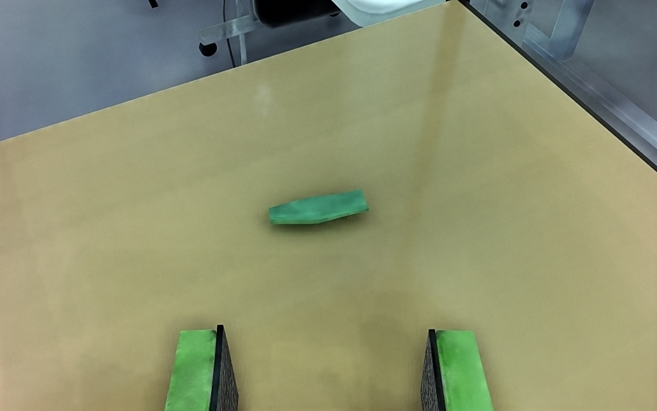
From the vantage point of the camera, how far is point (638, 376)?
131 millimetres

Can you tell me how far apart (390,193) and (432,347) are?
63 millimetres

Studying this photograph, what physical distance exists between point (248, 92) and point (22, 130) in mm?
1637

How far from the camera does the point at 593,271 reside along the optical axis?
14.8 centimetres

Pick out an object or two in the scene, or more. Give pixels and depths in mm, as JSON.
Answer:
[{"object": "green scrap", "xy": [314, 205], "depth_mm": 154}]

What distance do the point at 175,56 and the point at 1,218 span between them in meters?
1.76

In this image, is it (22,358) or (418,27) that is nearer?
(22,358)

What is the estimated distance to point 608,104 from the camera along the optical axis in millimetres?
1620

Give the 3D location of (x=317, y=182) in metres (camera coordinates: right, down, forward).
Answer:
(-0.003, -0.006, 0.164)

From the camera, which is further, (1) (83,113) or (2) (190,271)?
(1) (83,113)

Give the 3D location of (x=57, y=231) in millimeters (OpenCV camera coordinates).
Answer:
(-68, 6, 153)

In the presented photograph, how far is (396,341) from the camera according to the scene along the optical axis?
13.5cm

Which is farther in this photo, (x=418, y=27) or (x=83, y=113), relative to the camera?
(x=83, y=113)

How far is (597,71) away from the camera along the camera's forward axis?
1.80 m

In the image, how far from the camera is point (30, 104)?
167.6 centimetres

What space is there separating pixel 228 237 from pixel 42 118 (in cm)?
168.4

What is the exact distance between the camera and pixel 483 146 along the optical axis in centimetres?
17.4

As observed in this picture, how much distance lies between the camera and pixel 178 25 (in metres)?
1.91
